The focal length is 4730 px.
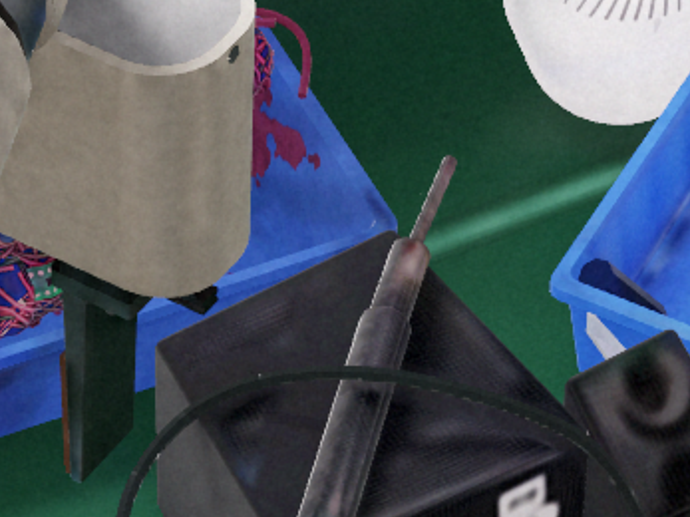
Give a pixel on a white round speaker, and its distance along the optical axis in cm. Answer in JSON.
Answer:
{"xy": [629, 36], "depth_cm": 175.0}

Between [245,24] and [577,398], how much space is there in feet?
1.343

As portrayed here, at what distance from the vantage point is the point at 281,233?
174.3 centimetres

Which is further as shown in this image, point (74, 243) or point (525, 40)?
point (525, 40)

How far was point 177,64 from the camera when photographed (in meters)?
1.209

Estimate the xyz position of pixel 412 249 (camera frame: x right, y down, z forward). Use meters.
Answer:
(0.023, -0.003, 1.601)

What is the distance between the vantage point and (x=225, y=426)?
5.120ft

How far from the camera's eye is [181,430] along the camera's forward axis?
61.46 inches

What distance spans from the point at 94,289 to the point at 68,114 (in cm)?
6.6

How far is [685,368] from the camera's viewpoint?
1.617 m

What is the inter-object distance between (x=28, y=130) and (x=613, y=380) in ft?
1.341

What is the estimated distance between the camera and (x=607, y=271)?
1669 millimetres

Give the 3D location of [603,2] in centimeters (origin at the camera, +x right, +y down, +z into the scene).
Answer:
(9.6, -9.4, 174.5)

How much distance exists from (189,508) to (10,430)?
0.311 feet

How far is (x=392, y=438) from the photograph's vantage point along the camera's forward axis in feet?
5.111

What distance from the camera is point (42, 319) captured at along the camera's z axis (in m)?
1.711
